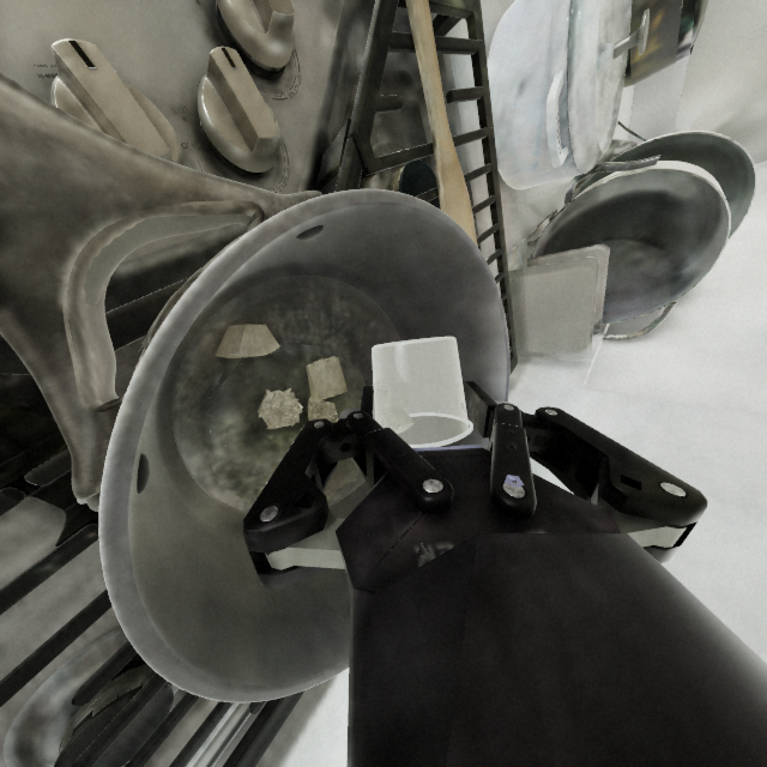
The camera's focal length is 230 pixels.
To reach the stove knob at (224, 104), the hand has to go left.
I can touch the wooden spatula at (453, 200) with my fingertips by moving 2.3 in right, 6.1 in up and 6.2 in forward.
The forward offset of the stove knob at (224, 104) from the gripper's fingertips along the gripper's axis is 1.4 in.
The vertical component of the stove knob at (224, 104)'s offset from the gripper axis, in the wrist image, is 6.5 in up.
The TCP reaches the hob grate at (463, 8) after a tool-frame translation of 2.5 in right, 12.6 in up and 8.0 in forward.
